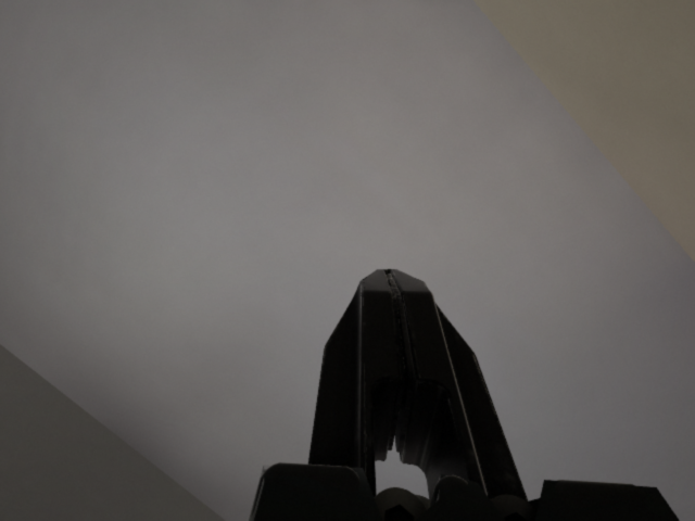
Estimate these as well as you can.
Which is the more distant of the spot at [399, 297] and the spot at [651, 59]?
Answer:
spot at [651, 59]
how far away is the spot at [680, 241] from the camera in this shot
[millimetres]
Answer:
569
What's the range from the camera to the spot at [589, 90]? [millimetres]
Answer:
419
